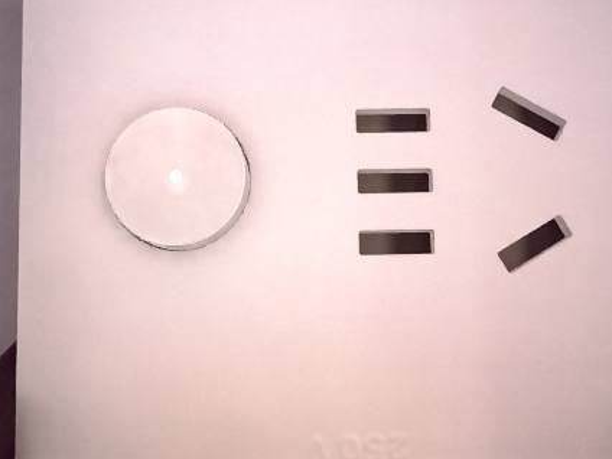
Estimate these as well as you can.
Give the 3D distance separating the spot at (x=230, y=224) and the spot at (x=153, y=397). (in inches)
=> About 0.8 in.
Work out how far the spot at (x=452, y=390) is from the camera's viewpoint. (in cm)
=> About 8.8 cm.
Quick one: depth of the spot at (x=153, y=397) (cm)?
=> About 8.8 cm.
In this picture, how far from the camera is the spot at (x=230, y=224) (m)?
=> About 0.090 m.
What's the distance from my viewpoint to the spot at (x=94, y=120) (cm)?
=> About 9.2 cm.
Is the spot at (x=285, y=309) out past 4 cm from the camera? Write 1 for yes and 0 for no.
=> 1
